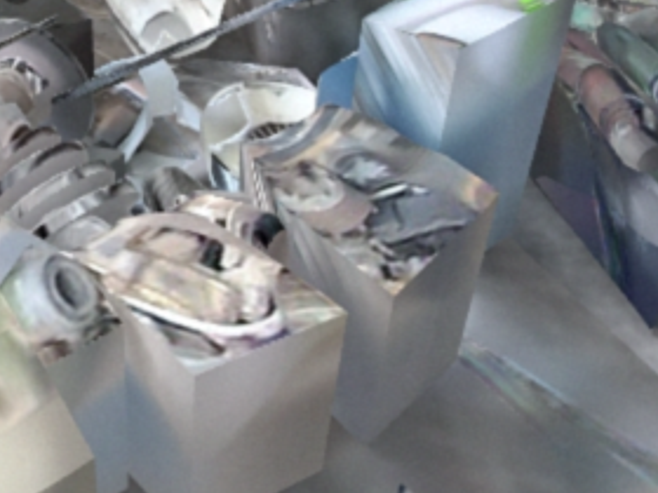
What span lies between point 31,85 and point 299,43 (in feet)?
0.793

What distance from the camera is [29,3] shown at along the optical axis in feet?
3.463

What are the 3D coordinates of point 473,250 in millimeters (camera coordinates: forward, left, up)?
(814, -88, -2)

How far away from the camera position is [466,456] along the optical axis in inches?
33.84

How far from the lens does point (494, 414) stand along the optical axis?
34.83 inches

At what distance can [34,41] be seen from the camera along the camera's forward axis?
972 mm

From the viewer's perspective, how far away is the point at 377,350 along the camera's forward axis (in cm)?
79.1

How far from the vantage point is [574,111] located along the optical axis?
0.989 meters

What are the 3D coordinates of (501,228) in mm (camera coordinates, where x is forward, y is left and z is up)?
(992, -129, 13)

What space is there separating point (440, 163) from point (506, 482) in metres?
0.209

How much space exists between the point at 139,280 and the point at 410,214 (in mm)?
172

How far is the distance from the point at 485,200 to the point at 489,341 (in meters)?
0.165

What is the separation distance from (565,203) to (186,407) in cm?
44.4

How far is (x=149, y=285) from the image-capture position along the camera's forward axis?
72.3 cm

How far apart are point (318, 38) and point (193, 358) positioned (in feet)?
1.599

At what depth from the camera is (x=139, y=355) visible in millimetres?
724

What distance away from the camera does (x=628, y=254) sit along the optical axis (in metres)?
0.979

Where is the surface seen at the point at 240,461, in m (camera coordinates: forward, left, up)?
(0.770, 0.052, -0.126)
